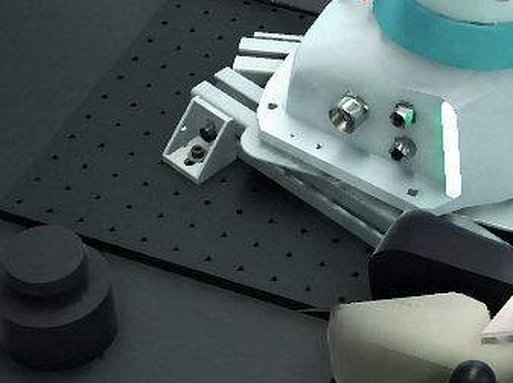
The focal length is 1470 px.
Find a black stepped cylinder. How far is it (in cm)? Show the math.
Position in the image: (49, 298)
Opposite edges: (59, 226), (59, 370)
Span in pixels = 370 - 226 = 144 px
Physical span ≈ 9.6 cm
Depth = focal length · physical span / span in pixels = 1470 · 9.6 / 144 = 98.0 cm
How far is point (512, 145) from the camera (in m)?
0.983
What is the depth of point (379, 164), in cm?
101.5
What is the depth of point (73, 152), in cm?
110.6
